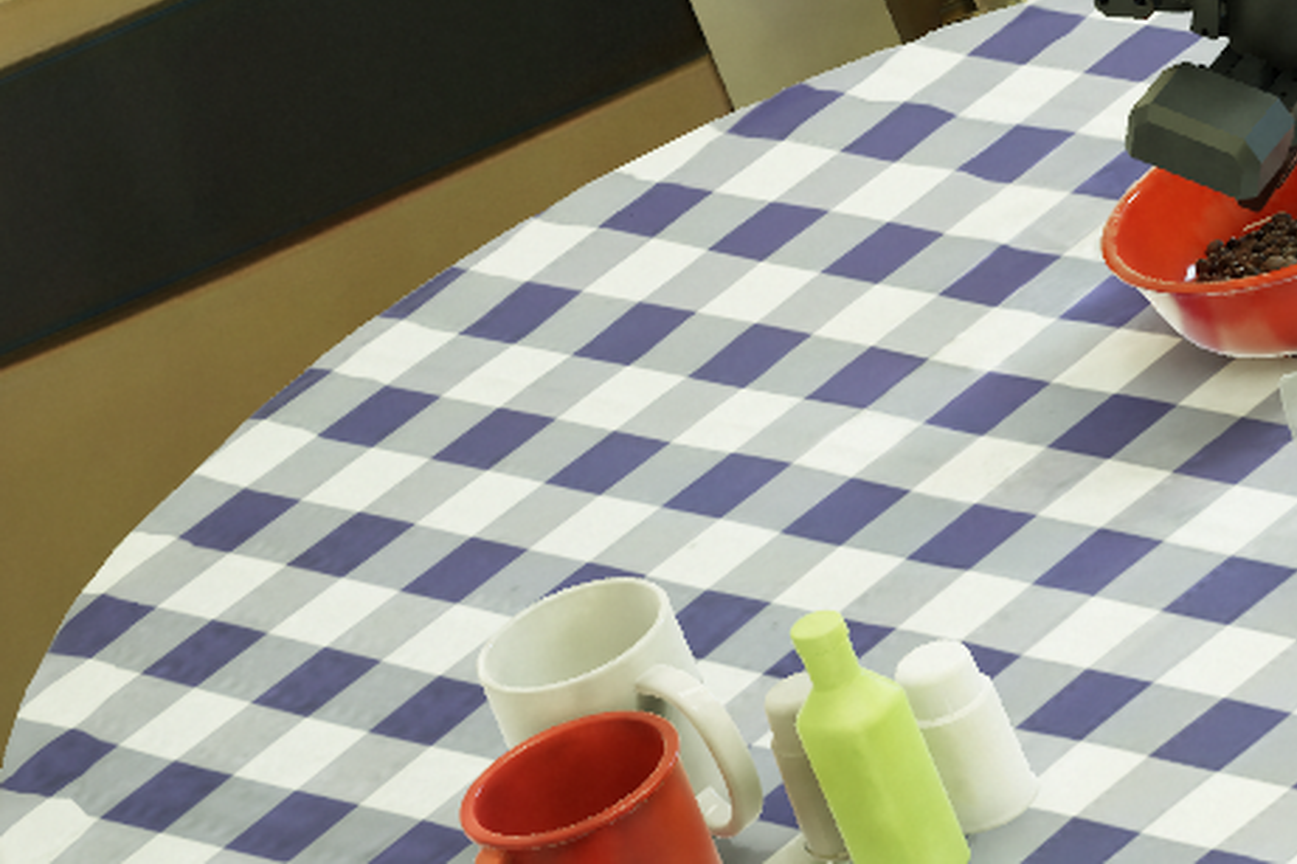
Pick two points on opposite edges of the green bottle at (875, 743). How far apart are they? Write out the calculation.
Real size ≈ 4.5 cm
Opposite edges: (813, 770), (916, 726)
Size in pixels = √((916 - 813)² + (770 - 726)²) = 112 px
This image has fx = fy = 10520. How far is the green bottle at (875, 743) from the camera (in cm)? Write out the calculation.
Distance from the camera = focal length × real size / size in pixels = 10520 × 4.5 / 112 = 422.7 cm
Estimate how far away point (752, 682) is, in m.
4.379
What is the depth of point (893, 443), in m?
4.531
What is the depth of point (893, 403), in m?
4.565
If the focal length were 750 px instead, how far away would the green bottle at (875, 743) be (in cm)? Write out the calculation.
Distance from the camera = focal length × real size / size in pixels = 750 × 4.5 / 112 = 30.1 cm
